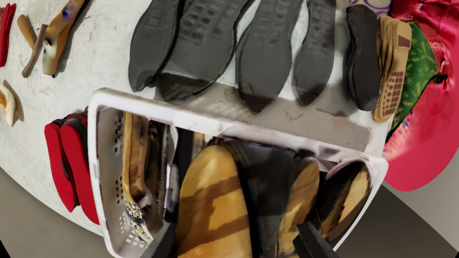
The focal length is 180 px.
Query: In the left-right direction, how far is the grey rubber outsole located at column 163, row 26 from the fingers? I need it in centimetres. Tell me briefly.
Result: Roughly 11.6 cm left.
Query: Want to know: the grey outsole located at column 258, row 53 or the tan sole located at column 395, row 93, nearer the gripper tips? Answer in a sentence.
Result: The grey outsole, it's closer.
Query: Compute the x-y correction (tool frame, no approach) needed to point the gripper at the point at column 147, row 128. I need it in centimetres. Answer in a sentence.
Result: Adjust 11.8 cm left and 7.6 cm up.
Query: Is the point at column 150, row 91 within a radius of 40 cm around the gripper fingertips? True or false?
Result: True
